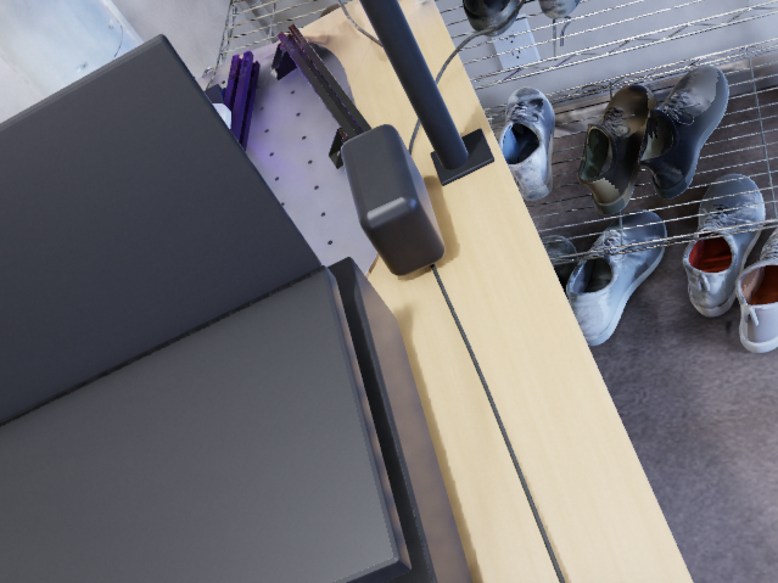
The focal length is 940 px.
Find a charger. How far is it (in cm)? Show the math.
Position in the image: (395, 217)
Edges: (367, 131), (414, 271)
Apparent span = sqrt((414 - 367)**2 + (271 - 131)**2) = 148 px
True span ~ 13.1 cm
Depth = focal length * true span / apparent span = 940 * 13.1 / 148 = 83.2 cm
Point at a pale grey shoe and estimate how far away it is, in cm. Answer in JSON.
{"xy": [533, 138], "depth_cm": 173.3}
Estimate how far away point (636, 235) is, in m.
1.678
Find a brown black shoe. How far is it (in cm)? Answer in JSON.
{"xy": [615, 130], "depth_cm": 158.9}
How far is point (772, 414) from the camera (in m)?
1.492
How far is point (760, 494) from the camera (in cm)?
143.9
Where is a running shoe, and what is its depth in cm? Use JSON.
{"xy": [767, 313], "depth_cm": 148.3}
